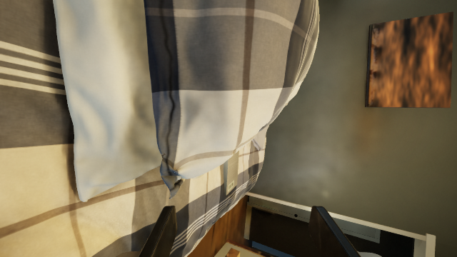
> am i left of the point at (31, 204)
No
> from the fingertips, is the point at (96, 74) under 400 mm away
Yes
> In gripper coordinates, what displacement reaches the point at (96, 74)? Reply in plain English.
Shift 141 mm left, 90 mm up and 76 mm forward.
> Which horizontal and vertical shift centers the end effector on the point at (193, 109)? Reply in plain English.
Approximately 46 mm left and 55 mm up.
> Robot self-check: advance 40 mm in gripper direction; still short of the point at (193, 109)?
Yes
